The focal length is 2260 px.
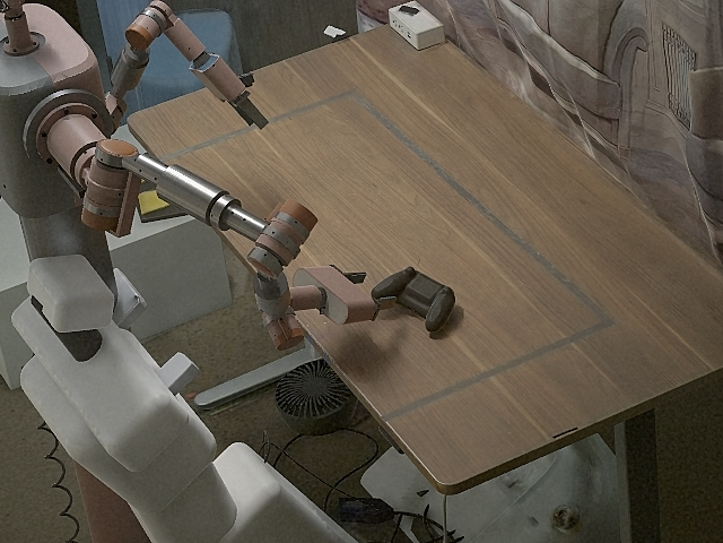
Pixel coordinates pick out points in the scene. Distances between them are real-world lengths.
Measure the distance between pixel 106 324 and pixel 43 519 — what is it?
117.2 centimetres

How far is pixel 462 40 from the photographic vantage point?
5.08m

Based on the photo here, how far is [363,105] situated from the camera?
494.0 centimetres

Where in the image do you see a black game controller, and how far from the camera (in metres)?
(434, 298), 4.283 metres

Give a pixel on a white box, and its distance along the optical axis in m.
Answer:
(407, 23), 5.113 m

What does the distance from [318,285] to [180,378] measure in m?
0.34

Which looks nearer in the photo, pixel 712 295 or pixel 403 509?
pixel 712 295

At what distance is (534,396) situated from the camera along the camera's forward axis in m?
4.07

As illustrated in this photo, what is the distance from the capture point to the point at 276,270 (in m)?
3.72

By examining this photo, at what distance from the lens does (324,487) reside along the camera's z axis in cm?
525.6

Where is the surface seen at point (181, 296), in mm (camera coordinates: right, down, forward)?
(-461, 65, 5784)

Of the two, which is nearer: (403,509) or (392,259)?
(392,259)

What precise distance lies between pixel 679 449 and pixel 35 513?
1.51m

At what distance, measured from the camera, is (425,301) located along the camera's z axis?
428.7 centimetres

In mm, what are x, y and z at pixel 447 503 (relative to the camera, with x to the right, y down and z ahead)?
(196, 525, 5118)

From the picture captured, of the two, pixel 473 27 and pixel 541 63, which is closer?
pixel 541 63

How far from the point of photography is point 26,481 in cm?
539.2

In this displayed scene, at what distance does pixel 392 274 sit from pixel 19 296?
152.9 centimetres

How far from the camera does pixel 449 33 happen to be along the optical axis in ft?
16.97
